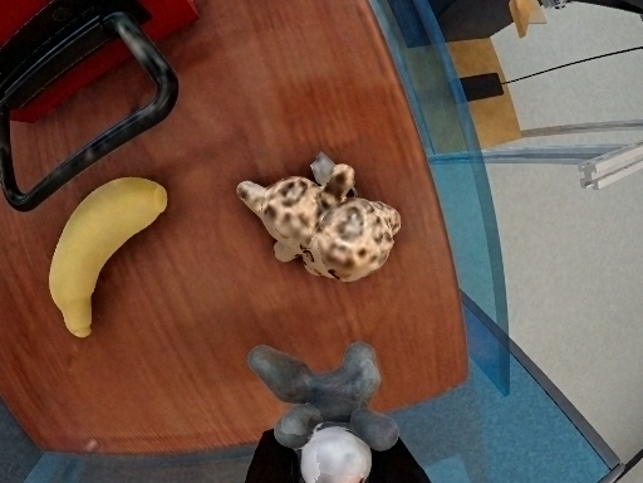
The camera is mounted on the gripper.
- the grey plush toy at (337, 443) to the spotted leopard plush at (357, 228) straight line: 0.074 m.
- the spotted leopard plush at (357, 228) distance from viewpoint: 0.115 m.
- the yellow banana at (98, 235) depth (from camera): 0.110 m.
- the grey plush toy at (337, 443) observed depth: 0.081 m.
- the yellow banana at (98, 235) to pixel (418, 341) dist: 0.168 m.
